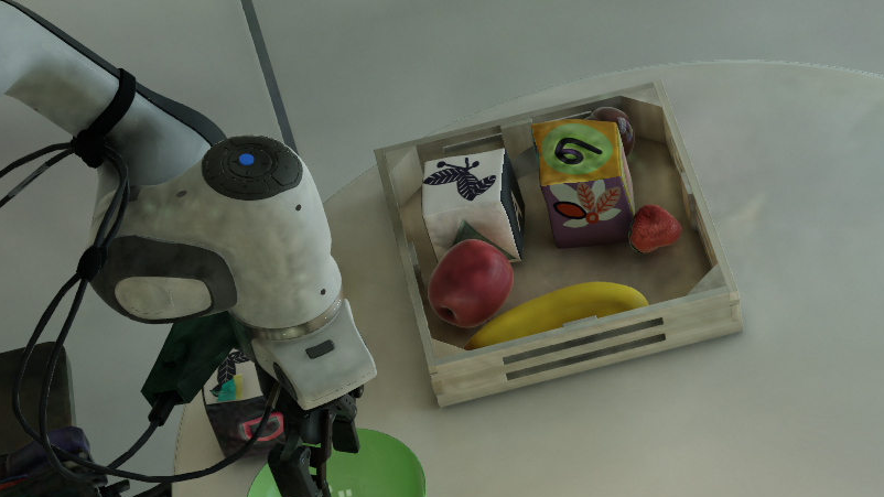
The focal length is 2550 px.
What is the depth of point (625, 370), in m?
2.29
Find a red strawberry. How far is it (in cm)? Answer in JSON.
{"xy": [650, 226], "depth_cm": 234.2}
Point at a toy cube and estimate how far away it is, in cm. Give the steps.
Location: (574, 191)
Endpoints: (574, 119), (597, 245)
Size in pixels = sqrt((597 - 574)^2 + (245 - 119)^2) = 128 px
Physical size: about 11.9 cm
Distance = focal length * physical size / size in pixels = 2550 * 11.9 / 128 = 237.1 cm
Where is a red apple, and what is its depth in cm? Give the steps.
Location: (462, 283)
Endpoints: (438, 315), (501, 252)
Size in pixels = sqrt((501 - 438)^2 + (315 - 252)^2) = 89 px
Physical size: about 8.1 cm
Distance = focal length * physical size / size in pixels = 2550 * 8.1 / 89 = 232.1 cm
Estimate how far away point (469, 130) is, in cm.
244.4
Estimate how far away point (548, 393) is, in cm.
228.1
